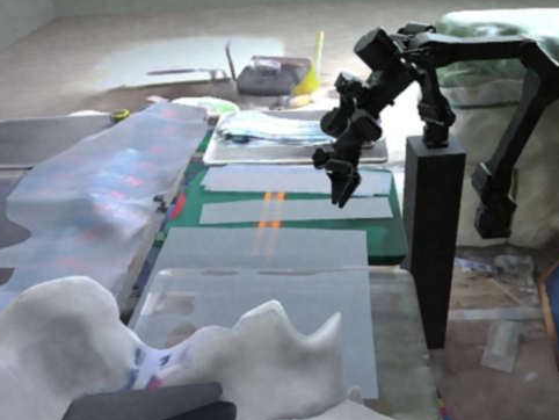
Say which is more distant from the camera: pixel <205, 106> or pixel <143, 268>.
pixel <205, 106>
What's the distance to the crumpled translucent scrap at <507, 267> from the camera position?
approximately 2.40 metres
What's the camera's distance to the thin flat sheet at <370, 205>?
approximately 1.44 metres
